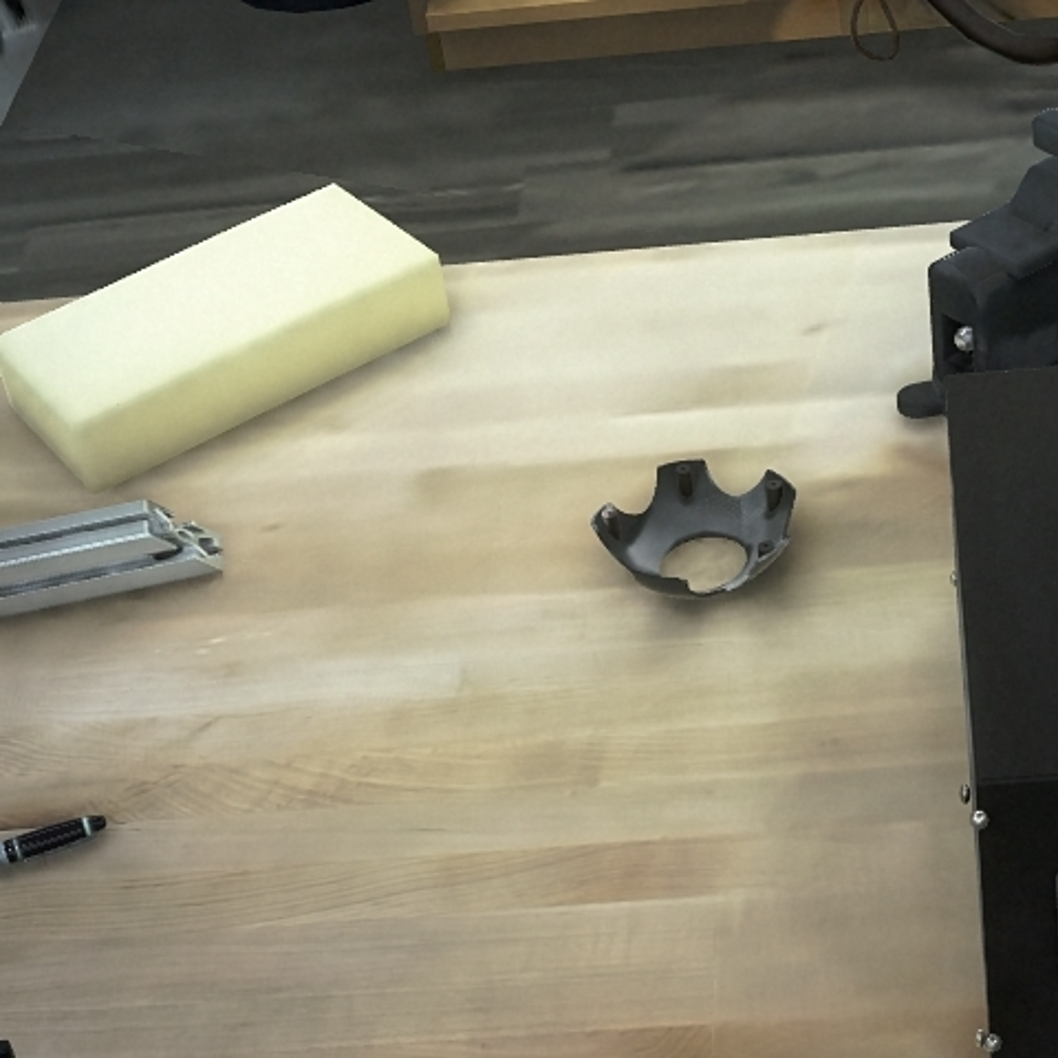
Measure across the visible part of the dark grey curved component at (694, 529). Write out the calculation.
True size: about 10.0 cm
Edges: (632, 573), (775, 473)
Size in pixels = sqrt((775 - 632)^2 + (573 - 473)^2) = 174 px
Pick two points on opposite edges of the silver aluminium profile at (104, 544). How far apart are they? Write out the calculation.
True size: about 4.9 cm
Edges: (97, 509), (114, 592)
Size in pixels = sqrt((114 - 97)^2 + (592 - 509)^2) = 85 px
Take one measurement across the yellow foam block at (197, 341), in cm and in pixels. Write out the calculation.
True size: about 26.6 cm
Edges: (28, 424), (411, 238)
Size in pixels = sqrt((411 - 28)^2 + (424 - 238)^2) = 426 px
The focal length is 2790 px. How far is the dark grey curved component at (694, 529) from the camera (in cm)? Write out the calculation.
Depth = focal length * true size / size in pixels = 2790 * 10.0 / 174 = 160.3 cm
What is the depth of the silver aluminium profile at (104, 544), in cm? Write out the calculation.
Depth = focal length * true size / size in pixels = 2790 * 4.9 / 85 = 160.8 cm
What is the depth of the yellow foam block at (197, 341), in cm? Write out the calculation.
Depth = focal length * true size / size in pixels = 2790 * 26.6 / 426 = 174.2 cm
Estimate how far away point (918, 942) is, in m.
1.32
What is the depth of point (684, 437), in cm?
167.6
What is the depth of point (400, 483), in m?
1.67
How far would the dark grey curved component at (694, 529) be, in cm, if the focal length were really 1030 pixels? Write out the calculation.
Depth = focal length * true size / size in pixels = 1030 * 10.0 / 174 = 59.2 cm
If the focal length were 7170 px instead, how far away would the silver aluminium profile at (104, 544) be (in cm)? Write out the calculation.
Depth = focal length * true size / size in pixels = 7170 * 4.9 / 85 = 413.3 cm
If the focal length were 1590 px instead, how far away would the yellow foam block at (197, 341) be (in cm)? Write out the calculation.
Depth = focal length * true size / size in pixels = 1590 * 26.6 / 426 = 99.3 cm
